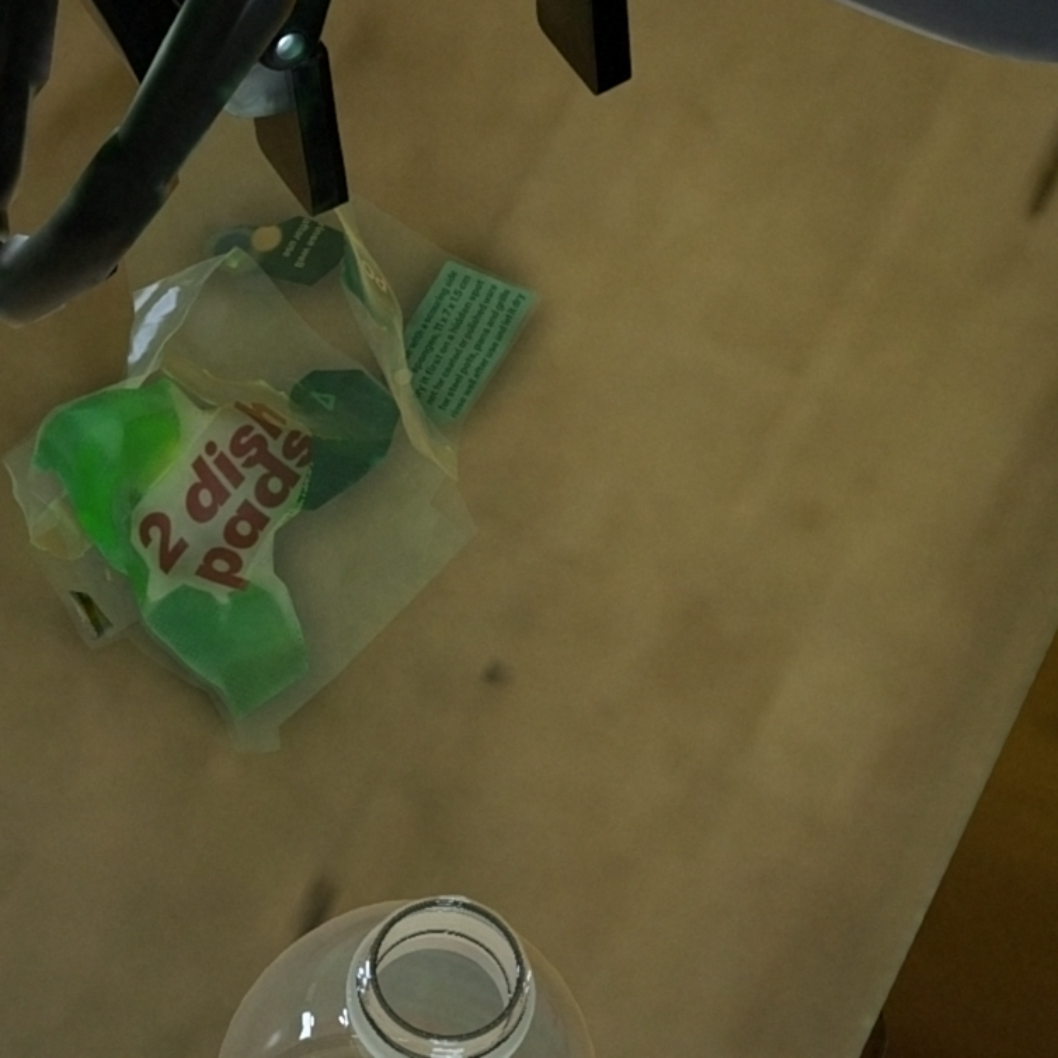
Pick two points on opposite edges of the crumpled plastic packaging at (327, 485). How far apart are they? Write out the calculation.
True size ~ 7.7 cm
Edges: (124, 361), (450, 561)
Size in the image = sqrt((450 - 124)**2 + (561 - 361)**2) = 382 px
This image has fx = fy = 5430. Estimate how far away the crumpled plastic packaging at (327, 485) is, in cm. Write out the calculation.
Distance from the camera = focal length * true size / size in the image = 5430 * 7.7 / 382 = 109.5 cm
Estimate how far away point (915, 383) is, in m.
1.115
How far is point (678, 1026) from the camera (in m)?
1.039
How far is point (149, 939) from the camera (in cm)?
103.4
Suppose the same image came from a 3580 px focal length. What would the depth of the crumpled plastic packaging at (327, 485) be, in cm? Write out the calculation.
Distance from the camera = focal length * true size / size in the image = 3580 * 7.7 / 382 = 72.2 cm
